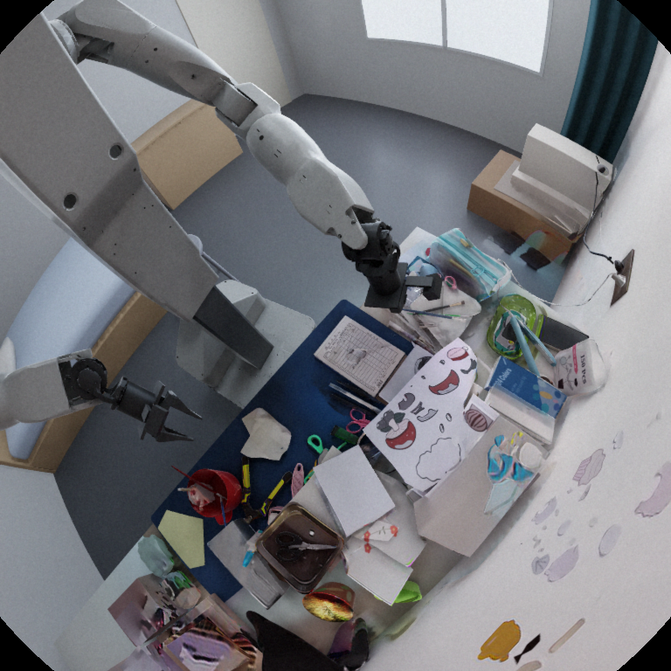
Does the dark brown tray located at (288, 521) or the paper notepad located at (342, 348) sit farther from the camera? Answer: The paper notepad.
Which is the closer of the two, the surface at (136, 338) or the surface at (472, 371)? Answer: The surface at (472, 371).
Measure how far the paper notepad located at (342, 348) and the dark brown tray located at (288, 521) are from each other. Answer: 15.9 in.
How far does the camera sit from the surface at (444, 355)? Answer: 23.7 in.
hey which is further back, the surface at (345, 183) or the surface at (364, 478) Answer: The surface at (364, 478).
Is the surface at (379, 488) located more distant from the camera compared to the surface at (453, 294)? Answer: No.
